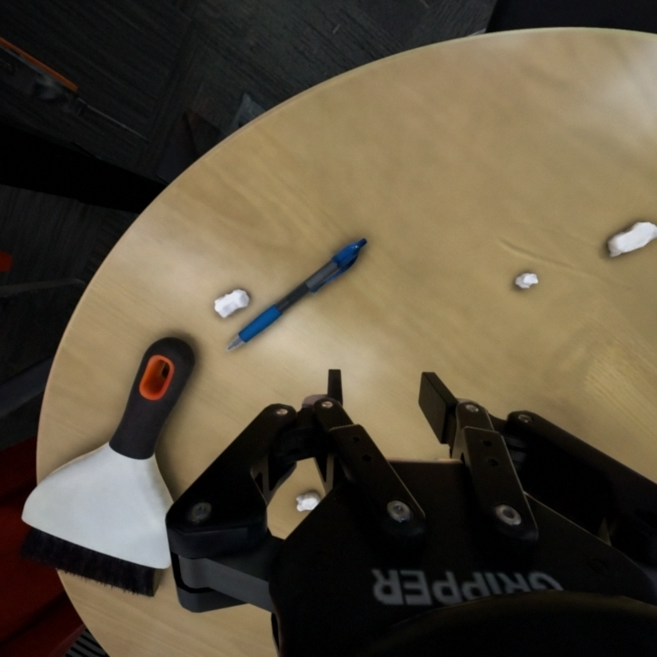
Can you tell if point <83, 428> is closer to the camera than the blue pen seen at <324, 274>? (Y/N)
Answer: N.
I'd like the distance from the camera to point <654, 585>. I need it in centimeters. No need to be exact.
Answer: Approx. 6 cm.
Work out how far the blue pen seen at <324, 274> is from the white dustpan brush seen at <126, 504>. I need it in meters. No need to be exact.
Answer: Approx. 0.26 m.
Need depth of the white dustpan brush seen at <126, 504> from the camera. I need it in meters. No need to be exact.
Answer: Approx. 0.25 m.
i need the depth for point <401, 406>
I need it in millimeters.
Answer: Approx. 262 mm.
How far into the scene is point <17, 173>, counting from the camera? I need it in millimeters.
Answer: Approx. 342 mm.
